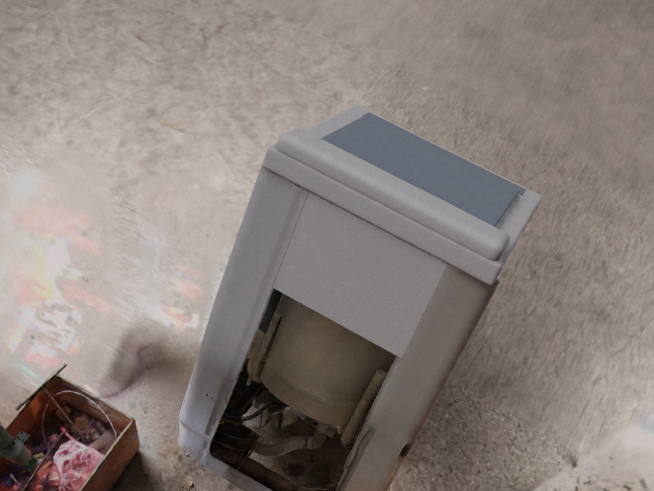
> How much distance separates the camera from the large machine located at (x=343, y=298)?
6.4 feet
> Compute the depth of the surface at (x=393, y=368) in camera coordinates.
6.4 feet
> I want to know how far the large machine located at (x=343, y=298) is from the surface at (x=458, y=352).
0.9 feet
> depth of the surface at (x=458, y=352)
6.3 feet
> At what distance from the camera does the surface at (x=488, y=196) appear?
6.8 feet
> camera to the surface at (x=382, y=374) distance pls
7.0 feet
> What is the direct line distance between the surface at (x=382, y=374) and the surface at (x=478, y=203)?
1.6 feet
